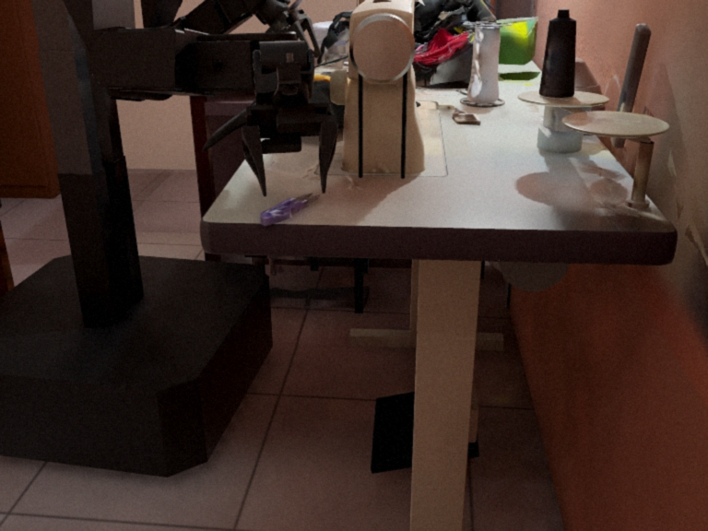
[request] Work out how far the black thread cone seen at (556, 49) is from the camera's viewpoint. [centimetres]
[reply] Approximately 98.7 cm.
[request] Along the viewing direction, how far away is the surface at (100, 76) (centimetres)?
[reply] Approximately 108.0 cm.
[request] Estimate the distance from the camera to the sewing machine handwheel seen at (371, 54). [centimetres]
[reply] The depth is 89.7 cm.
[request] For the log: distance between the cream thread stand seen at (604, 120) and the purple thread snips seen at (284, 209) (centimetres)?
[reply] Close to 39.9 cm.
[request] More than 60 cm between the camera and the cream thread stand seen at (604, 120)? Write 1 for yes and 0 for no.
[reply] 1
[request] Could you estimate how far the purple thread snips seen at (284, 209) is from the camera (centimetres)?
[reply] Roughly 86.4 cm from the viewpoint.
